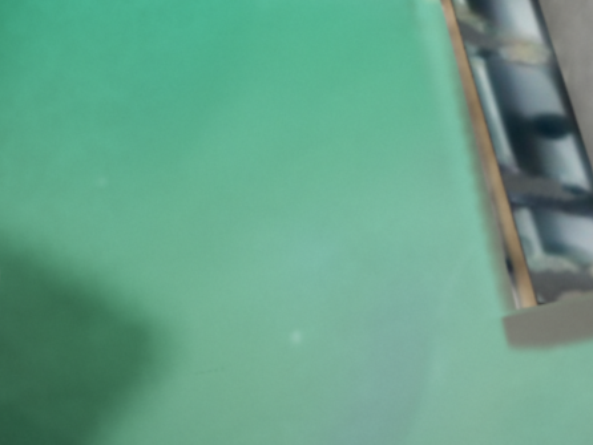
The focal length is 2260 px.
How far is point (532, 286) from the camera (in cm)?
45.4
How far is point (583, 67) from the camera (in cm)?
57.2
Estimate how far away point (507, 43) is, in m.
0.478
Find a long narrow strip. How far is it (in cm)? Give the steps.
Location: (543, 202)
Edges: (477, 93), (561, 69)
Size in pixels = sqrt((561 - 477)^2 + (93 - 69)^2) = 87 px
Real size ≈ 1.9 cm
Depth = focal length * real size / size in pixels = 2260 * 1.9 / 87 = 49.4 cm
